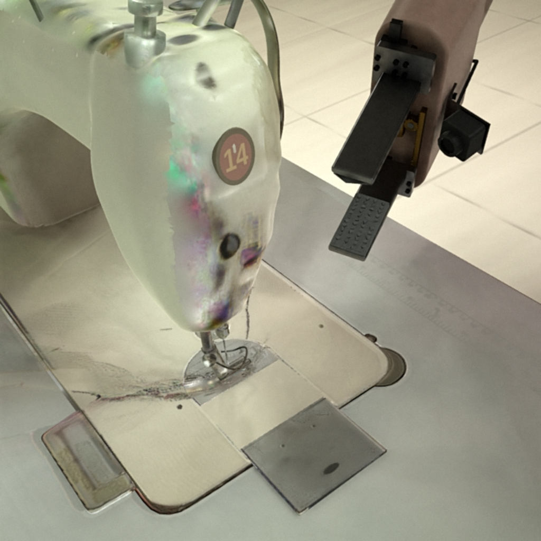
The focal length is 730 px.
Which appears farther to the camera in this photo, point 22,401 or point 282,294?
point 282,294

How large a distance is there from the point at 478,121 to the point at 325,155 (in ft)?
5.916

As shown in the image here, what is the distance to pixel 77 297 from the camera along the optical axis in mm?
560

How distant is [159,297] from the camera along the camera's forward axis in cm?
39.2

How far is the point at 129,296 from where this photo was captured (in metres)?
0.555

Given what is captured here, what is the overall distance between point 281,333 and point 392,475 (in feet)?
0.448

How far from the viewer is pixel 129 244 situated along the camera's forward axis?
382 mm

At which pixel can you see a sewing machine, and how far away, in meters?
(162, 358), 0.497 meters

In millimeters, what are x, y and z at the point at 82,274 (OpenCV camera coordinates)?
(-150, 3, 583)

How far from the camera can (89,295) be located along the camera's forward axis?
560mm

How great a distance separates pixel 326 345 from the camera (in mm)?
493

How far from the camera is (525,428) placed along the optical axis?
0.424 metres

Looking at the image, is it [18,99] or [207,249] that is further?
[18,99]

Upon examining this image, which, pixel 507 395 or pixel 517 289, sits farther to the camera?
pixel 517 289

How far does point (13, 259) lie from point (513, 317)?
1.310 ft

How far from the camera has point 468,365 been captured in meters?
0.467

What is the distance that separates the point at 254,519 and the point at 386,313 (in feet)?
0.603

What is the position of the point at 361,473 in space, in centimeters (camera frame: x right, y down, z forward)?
(5.1, 11.4, 41.0)
